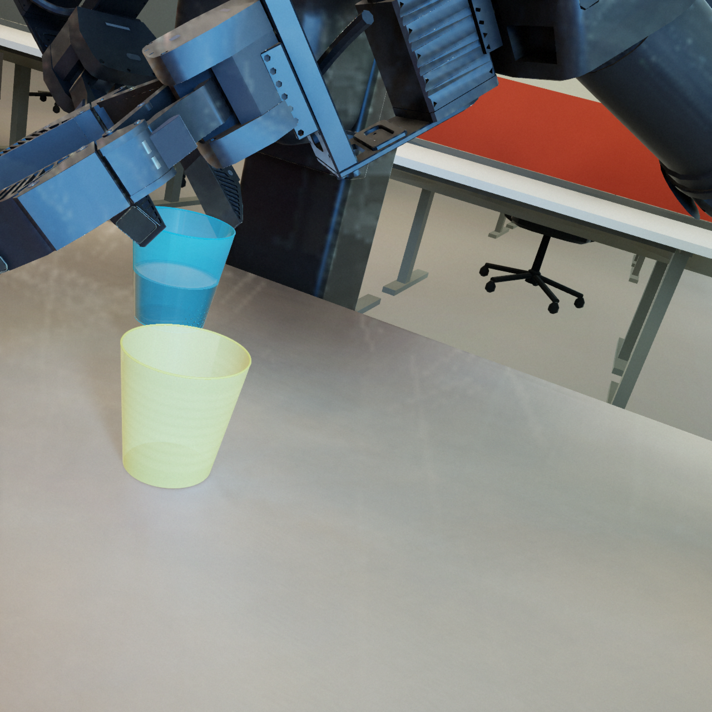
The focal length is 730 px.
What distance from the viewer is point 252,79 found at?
32.2 cm

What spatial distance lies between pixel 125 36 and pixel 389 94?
0.270 m

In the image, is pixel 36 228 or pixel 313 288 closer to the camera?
pixel 36 228

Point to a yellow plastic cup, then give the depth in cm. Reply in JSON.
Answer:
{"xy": [168, 437], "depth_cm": 41.6}

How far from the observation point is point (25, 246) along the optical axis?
11.38 inches

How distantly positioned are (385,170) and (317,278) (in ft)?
0.653

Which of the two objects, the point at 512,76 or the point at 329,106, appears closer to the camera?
the point at 329,106

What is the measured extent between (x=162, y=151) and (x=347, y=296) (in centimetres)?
76.5

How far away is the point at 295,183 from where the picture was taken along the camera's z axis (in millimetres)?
921

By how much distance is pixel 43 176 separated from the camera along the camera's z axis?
28.7 cm

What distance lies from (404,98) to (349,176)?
0.480m

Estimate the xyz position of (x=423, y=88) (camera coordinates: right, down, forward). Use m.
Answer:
(0.033, -0.130, 0.352)

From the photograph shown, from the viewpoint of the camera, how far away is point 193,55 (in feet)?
1.011

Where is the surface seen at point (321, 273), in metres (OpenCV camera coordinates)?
(-0.045, -0.107, 0.943)

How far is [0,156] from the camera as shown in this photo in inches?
14.95

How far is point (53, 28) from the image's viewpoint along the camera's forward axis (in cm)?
60.4

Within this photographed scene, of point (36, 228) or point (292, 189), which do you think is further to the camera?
point (292, 189)

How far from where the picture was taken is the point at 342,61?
2.396ft
